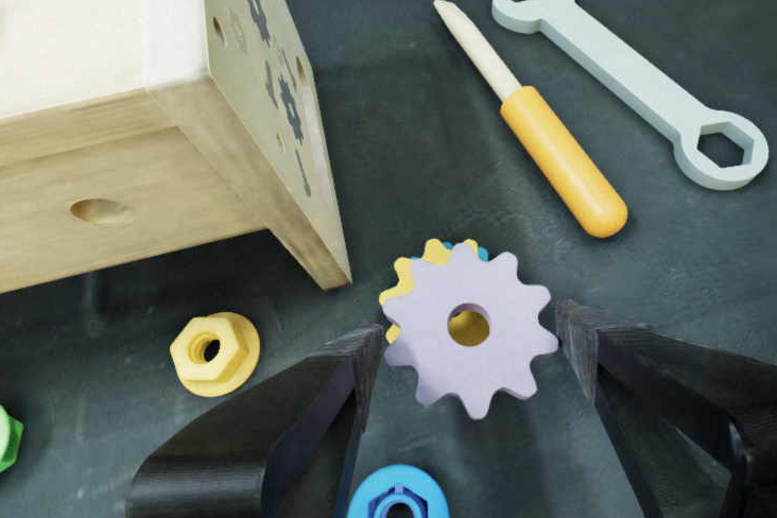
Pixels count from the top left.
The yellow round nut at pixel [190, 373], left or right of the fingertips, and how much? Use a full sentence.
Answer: Compared with the fingertips, the yellow round nut at pixel [190, 373] sits off to the side by 10.3cm left.
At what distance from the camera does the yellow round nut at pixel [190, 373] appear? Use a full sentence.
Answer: The depth of the yellow round nut at pixel [190, 373] is 18.0cm.
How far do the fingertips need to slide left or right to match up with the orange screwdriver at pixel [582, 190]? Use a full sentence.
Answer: The sideways correction needed to align the end effector with the orange screwdriver at pixel [582, 190] is 5.2cm right.
